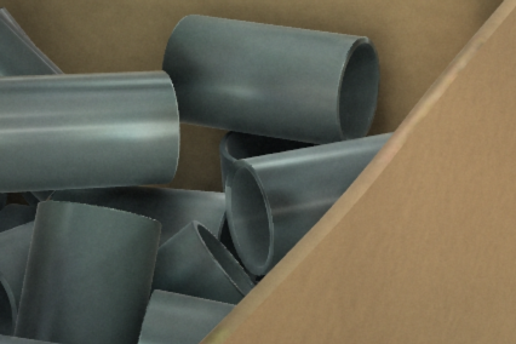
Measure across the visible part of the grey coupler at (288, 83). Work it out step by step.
Real span ~ 5.5 cm
Endpoints: (162, 66), (378, 95)
Span in pixels = sqrt((378 - 162)**2 + (95 - 66)**2) = 218 px
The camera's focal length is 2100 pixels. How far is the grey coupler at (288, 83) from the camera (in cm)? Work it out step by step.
Depth = focal length * real span / span in pixels = 2100 * 5.5 / 218 = 53.0 cm
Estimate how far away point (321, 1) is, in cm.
53.3
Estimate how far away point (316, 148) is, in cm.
50.1
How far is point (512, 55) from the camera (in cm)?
48.1
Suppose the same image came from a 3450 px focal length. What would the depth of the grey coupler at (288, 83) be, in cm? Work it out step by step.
Depth = focal length * real span / span in pixels = 3450 * 5.5 / 218 = 87.0 cm
